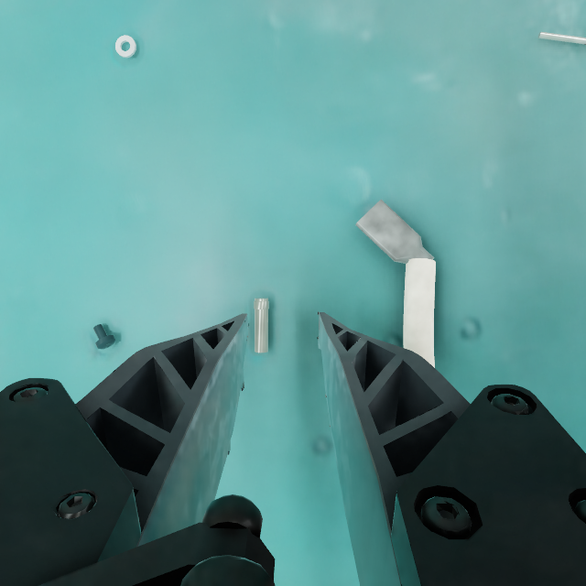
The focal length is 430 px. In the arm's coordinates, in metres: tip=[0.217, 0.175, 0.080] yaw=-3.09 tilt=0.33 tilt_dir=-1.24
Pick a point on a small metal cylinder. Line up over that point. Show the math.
Small metal cylinder: at (260, 342)
Spot straight below the gripper: (293, 327)
Gap right in the image ≈ -0.010 m
Gap up in the image ≈ -0.004 m
Image right, in the arm's axes = (cos(yaw), sin(yaw)) = (cos(-3.09), sin(-3.09)) = (-0.999, -0.052)
Image up, in the arm's axes = (-sin(yaw), cos(yaw)) = (0.052, -0.999)
Move = gap right × image right + gap up × image up = -0.010 × (-0.999, -0.052) + (-0.004) × (0.052, -0.999) = (0.010, 0.005) m
Goal = tip + move = (0.217, 0.175) + (0.010, 0.005) = (0.227, 0.180) m
Length of the move = √(0.010² + 0.005²) = 0.011 m
Lined up before moving (within 0.02 m)? 0.011 < 0.02, so yes
